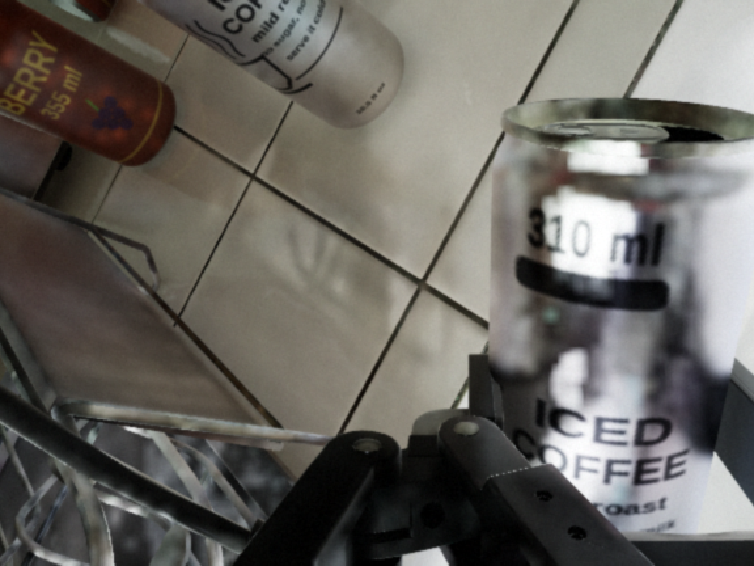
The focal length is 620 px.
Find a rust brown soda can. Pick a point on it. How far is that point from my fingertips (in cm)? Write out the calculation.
Where the fingertips would meet: at (589, 385), depth ~ 16.9 cm
Rust brown soda can: at (56, 70), depth ~ 36.8 cm
Ahead = object depth - fingertip depth = 36.8 - 16.9 = 19.9 cm
Right of the fingertips ~ -27.4 cm
Down from the fingertips ~ -15.4 cm
Straight-line distance = sqrt(ahead**2 + right**2 + down**2) = sqrt(19.9**2 + (-27.4)**2 + (-15.4)**2) = 37.2 cm
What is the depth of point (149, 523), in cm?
31.2
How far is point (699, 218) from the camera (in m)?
0.108
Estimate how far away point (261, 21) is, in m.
0.248
